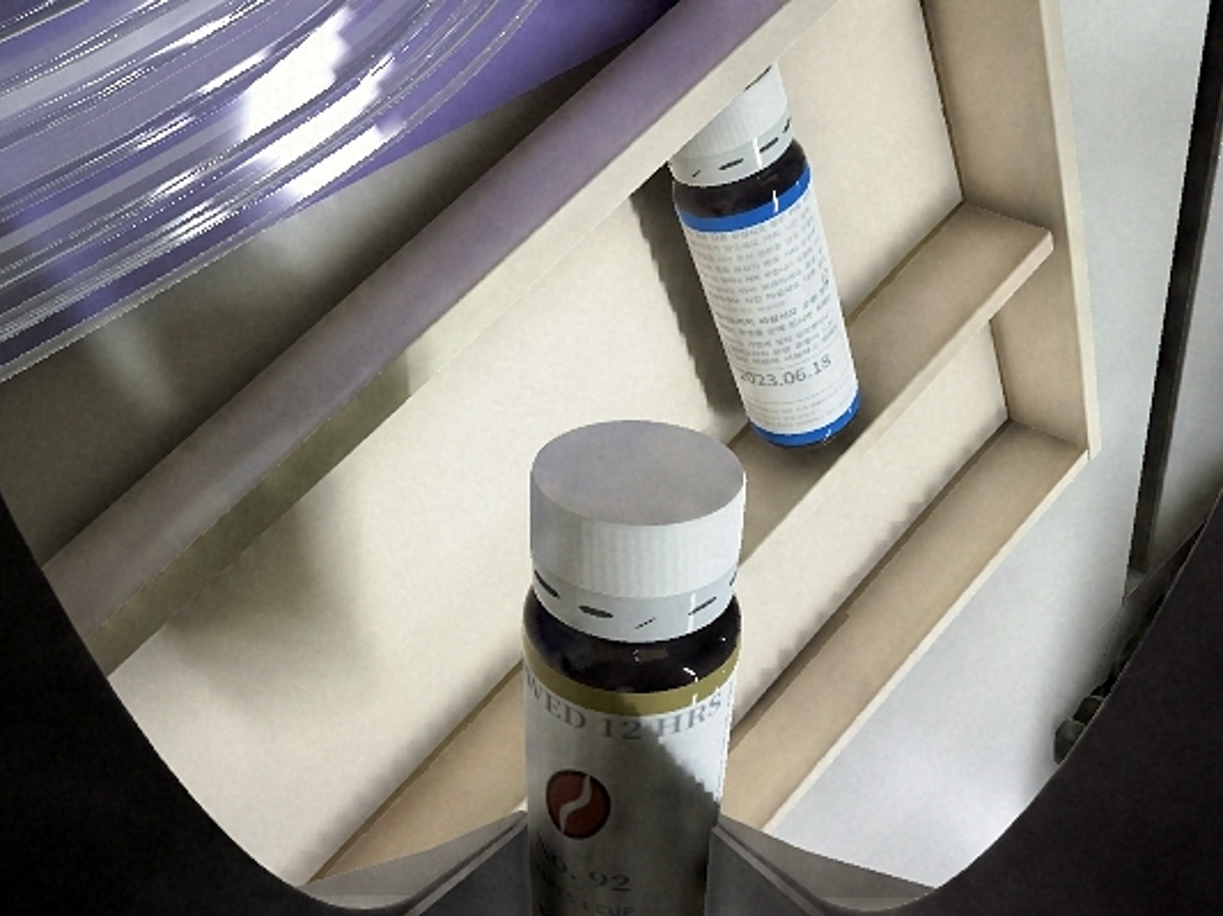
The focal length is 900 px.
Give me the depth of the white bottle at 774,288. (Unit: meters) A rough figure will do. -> 0.16 meters
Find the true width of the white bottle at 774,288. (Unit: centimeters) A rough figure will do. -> 2 centimeters
